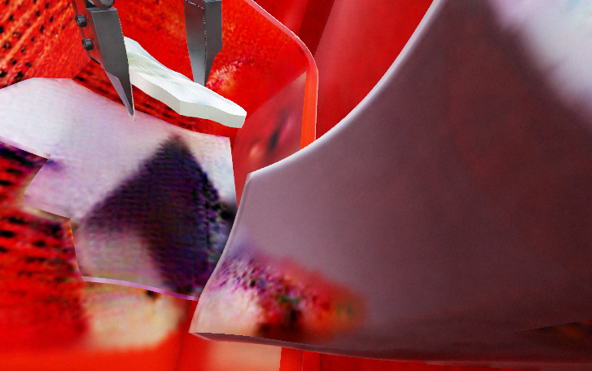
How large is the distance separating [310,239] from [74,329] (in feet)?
0.523

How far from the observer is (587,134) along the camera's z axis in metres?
0.069

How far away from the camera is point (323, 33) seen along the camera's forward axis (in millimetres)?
513

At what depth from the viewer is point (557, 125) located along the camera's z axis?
0.075 metres

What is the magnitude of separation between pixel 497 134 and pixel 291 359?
0.438 feet

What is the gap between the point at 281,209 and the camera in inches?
7.49

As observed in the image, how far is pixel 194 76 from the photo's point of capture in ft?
0.682

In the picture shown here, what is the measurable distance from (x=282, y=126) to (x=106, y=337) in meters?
0.194

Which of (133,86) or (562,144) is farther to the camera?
(133,86)

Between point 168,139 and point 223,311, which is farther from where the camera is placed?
point 168,139

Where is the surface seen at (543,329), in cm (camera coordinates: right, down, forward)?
(5.6, 3.3, 7.5)

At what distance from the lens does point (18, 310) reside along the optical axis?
0.186 meters

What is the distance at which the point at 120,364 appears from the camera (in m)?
0.206

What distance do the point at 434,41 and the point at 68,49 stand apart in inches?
10.55

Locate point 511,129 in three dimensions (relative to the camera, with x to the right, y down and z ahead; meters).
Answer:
(0.057, -0.015, 0.087)

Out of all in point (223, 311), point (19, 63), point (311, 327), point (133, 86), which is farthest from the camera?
point (133, 86)

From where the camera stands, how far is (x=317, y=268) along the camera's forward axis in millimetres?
147

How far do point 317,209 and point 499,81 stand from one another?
0.321ft

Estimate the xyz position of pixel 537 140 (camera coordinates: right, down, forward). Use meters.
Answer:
(0.058, -0.011, 0.080)

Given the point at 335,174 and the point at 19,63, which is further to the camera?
the point at 19,63

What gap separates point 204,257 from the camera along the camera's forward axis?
0.207 m

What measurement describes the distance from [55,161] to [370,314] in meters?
0.201

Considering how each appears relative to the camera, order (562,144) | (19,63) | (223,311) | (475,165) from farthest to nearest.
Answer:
(19,63)
(223,311)
(475,165)
(562,144)
